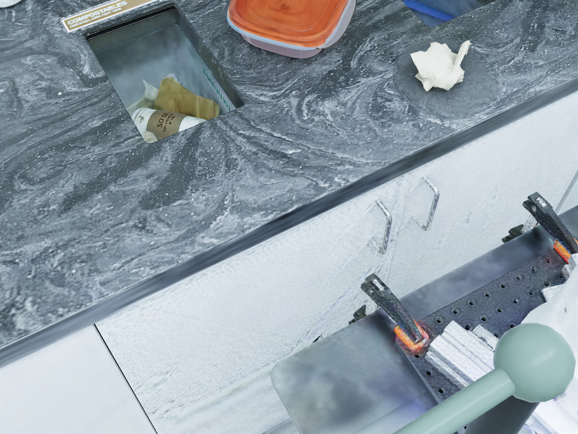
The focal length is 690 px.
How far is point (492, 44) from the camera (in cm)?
99.1
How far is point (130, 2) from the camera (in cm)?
104.5
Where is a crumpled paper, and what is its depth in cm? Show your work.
Location: (432, 66)
Edges: (440, 43), (442, 88)
Span in the image = sqrt((442 - 440)**2 + (88 - 43)**2) = 45 px
Actual span ~ 6.2 cm
Distance from the camera = focal length * actual span / span in the image = 690 * 6.2 / 45 = 95.1 cm
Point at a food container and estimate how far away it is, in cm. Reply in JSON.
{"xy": [265, 42], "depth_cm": 96.0}
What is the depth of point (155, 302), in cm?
86.2
